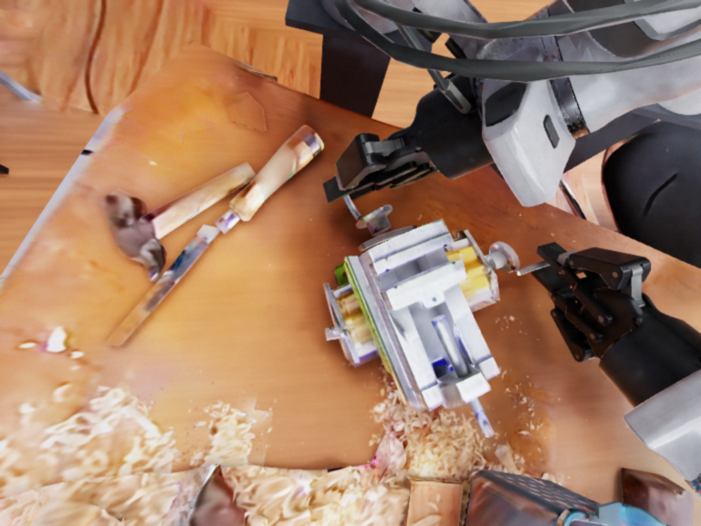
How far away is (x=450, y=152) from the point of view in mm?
258

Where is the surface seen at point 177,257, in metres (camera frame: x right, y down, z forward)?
(-0.193, -0.006, 0.373)

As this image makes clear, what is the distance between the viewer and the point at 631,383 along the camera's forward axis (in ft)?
0.853

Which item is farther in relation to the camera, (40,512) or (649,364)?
(40,512)

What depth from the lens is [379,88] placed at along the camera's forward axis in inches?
24.47

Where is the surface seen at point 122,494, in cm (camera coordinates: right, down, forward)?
(-22.5, 22.8, 33.0)

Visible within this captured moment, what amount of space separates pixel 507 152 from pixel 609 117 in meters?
0.081

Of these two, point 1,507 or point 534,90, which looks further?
point 1,507

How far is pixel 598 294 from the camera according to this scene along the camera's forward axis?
305 millimetres

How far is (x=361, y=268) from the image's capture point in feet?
1.083

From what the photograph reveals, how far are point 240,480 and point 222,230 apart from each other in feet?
0.867

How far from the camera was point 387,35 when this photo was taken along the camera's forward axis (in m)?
0.451

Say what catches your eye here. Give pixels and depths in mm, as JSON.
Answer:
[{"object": "wood chisel", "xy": [291, 154], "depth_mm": 392}, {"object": "flat orange-brown pentagon", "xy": [242, 110], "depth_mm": 419}]

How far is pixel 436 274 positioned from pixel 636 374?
6.55 inches

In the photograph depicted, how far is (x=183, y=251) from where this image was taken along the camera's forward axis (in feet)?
1.232

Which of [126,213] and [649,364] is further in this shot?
[126,213]

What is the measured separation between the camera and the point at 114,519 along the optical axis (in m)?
0.317

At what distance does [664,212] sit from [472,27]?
3.125ft
